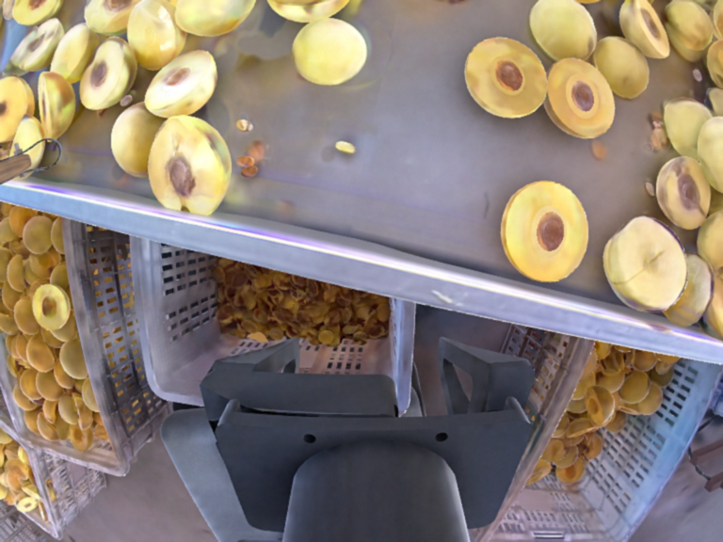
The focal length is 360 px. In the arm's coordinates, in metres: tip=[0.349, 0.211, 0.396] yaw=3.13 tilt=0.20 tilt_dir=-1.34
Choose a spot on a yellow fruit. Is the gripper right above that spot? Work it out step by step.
Yellow fruit: pixel (546, 190)
Where the gripper would land: (375, 264)
Error right in the picture ~ 0.123 m
Error up in the picture ~ 0.096 m
Picture right, in the arm's axes = (cos(yaw), sin(yaw)) = (cos(3.13), sin(3.13)) = (-1.000, 0.012)
Picture up, in the arm's axes = (-sin(yaw), cos(yaw)) = (-0.012, -1.000)
Move = error right * picture right + error up * picture up = 0.123 * (-1.000, 0.012) + 0.096 * (-0.012, -1.000) = (-0.124, -0.095) m
Goal = tip + move = (0.349, 0.211) + (-0.124, -0.095) = (0.225, 0.116) m
Length of the move = sqrt((-0.124)**2 + (-0.095)**2) = 0.156 m
Lined up (within 0.02 m)? 0.156 >= 0.02, so no
